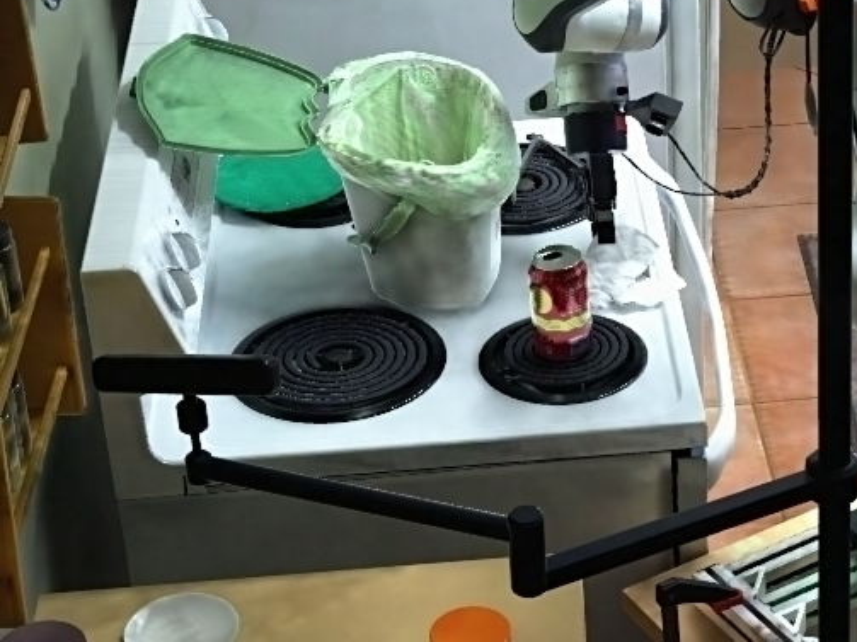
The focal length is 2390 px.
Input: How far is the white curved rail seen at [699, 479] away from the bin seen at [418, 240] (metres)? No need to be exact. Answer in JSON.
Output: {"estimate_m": 0.4}
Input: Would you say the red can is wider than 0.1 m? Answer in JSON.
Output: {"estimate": false}
